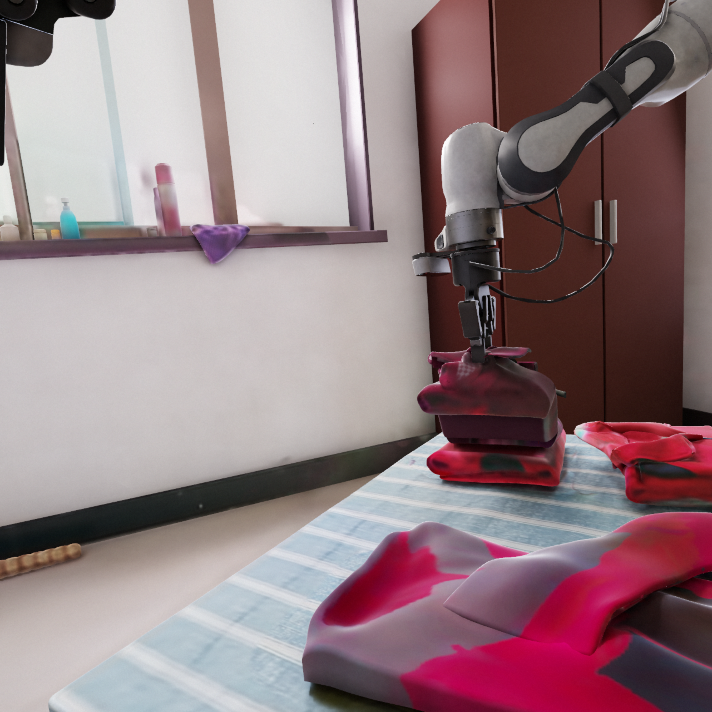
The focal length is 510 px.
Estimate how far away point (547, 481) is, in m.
0.841
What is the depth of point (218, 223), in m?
2.016
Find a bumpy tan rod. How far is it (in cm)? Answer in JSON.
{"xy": [14, 564], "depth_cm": 161.1}
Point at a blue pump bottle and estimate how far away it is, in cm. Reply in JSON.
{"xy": [65, 227], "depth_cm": 172.8}
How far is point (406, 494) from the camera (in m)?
0.884
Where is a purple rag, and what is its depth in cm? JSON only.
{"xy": [225, 241], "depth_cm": 186.1}
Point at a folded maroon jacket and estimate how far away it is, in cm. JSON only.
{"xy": [464, 401], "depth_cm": 81.8}
